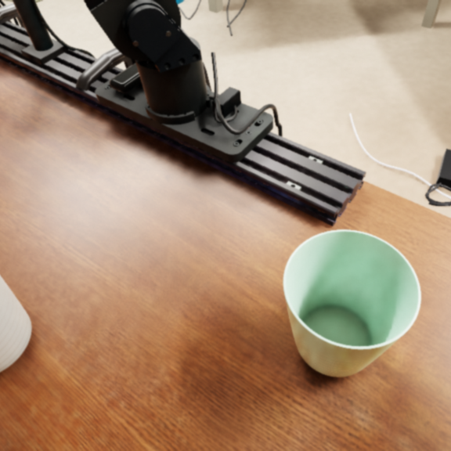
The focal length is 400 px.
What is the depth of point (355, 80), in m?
1.759
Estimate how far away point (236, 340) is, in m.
0.297
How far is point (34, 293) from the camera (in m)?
0.331
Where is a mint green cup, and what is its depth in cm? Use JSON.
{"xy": [355, 278], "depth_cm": 27.9}
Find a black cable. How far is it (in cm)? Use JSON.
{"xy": [68, 47], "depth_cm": 52.2}
